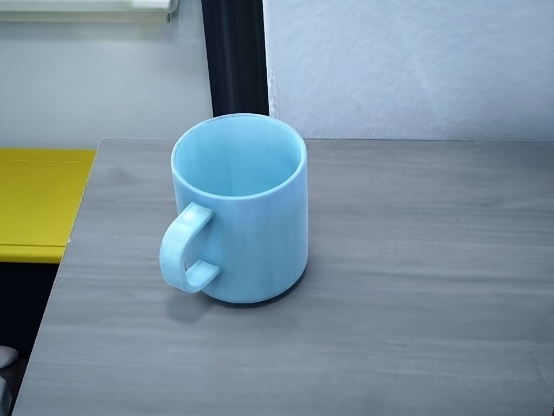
If I'm looking through this camera, how far away is the light blue mug at column 251, row 162 (inches)? Answer: 31.7 in
Say how far the light blue mug at column 251, row 162 is from point column 32, row 404. (Unit: inches) Answer: 9.2 in
Is it point column 386, row 129 or point column 32, row 404 that's farther from the camera? Answer: Point column 386, row 129
Give the depth of point column 494, row 15 relative to the camera. (Unit: inches) Answer: 34.0 in
What's the distance from my viewpoint to point column 160, row 56 (inches)? Answer: 47.1 in
Tell me which of point column 17, row 216 and point column 429, row 155 sits nearer to the lens. Answer: Point column 429, row 155
Roughly how far is point column 429, row 155 from point column 17, row 216 in the actual scene (inches)? Answer: 19.2 in
